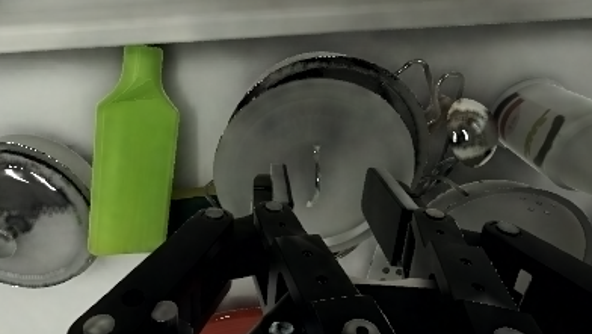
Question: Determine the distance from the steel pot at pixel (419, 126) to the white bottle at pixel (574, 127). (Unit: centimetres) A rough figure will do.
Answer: 6 centimetres.

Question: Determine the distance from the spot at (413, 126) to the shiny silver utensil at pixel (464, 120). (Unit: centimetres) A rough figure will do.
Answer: 3 centimetres.

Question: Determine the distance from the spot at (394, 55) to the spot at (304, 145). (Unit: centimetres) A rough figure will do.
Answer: 7 centimetres.

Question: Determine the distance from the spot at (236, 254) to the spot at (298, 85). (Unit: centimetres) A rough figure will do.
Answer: 9 centimetres.

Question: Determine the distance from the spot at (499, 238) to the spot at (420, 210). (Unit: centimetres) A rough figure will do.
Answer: 2 centimetres.

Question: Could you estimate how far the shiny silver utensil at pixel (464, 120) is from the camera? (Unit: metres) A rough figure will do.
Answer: 0.22 metres.

